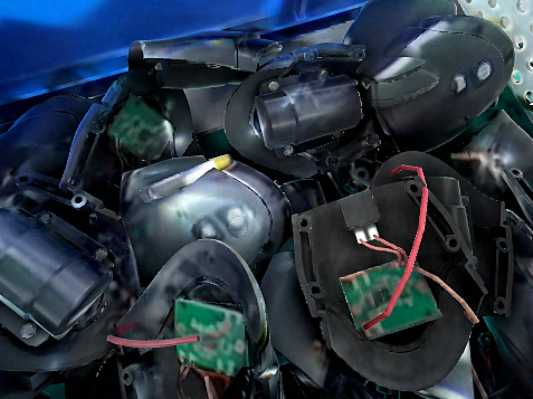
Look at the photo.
**Question:** What distance along the pointing axis separates the jaws from the dark grey casing at [240, 57]?
**Answer:** 0.066 m

**Question:** Relative to the gripper's current aim, how far over and up or down is the dark grey casing at [240, 57]?
**Answer:** Left by 0.009 m and up by 0.073 m

